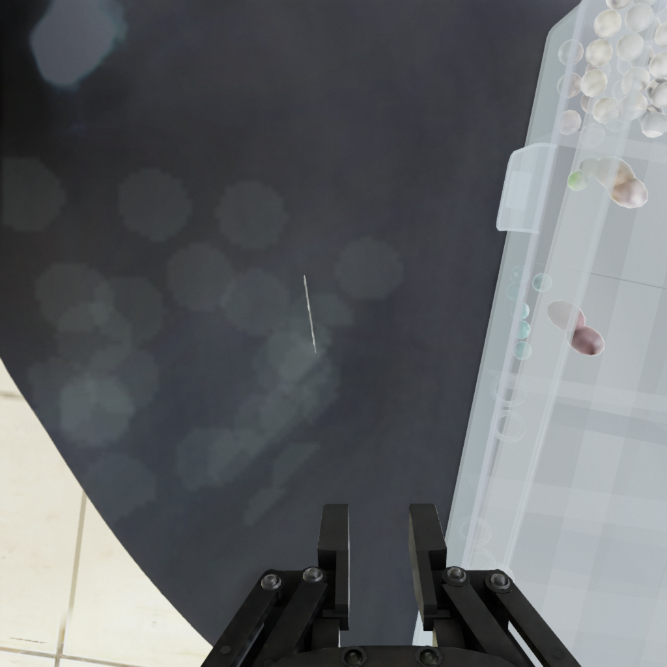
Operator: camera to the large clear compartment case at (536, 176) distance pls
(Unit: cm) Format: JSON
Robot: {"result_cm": 22.4}
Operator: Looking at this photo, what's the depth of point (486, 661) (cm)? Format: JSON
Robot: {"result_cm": 12.2}
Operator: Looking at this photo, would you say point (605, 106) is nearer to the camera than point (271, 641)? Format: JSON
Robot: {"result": false}
